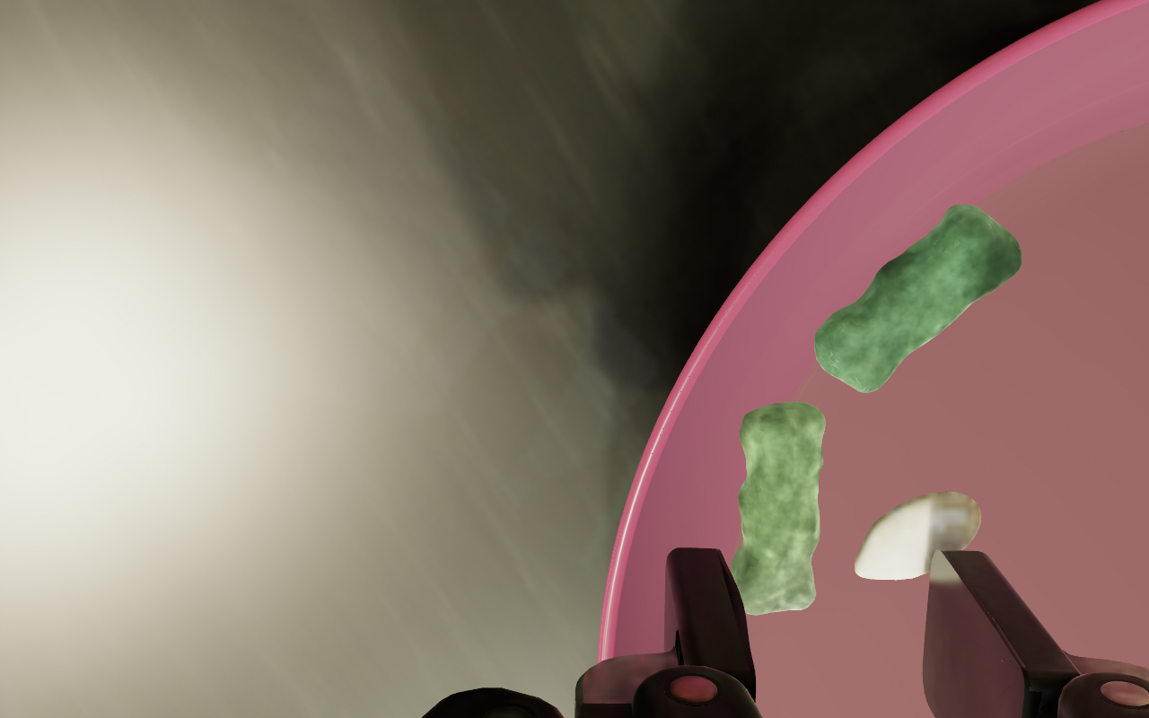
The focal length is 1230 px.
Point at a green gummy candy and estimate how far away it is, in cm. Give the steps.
Location: (936, 285)
Endpoints: (831, 374), (1000, 224)
Size in pixels = sqrt((1000 - 831)^2 + (374 - 224)^2) = 226 px
Real size: about 2.8 cm
Distance = focal length * real size / size in pixels = 1230 * 2.8 / 226 = 15.2 cm
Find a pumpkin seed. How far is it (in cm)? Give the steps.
Location: (916, 534)
Endpoints: (858, 575), (972, 499)
Size in pixels = sqrt((972 - 858)^2 + (575 - 499)^2) = 137 px
Real size: about 1.9 cm
Distance = focal length * real size / size in pixels = 1230 * 1.9 / 137 = 17.1 cm
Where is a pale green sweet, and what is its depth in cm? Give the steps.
Location: (782, 520)
Endpoints: (771, 611), (784, 402)
Size in pixels = sqrt((784 - 771)^2 + (611 - 402)^2) = 209 px
Real size: about 2.9 cm
Distance = focal length * real size / size in pixels = 1230 * 2.9 / 209 = 17.1 cm
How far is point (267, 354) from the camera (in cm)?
17.2
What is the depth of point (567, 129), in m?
0.16
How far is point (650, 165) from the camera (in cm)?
16.5
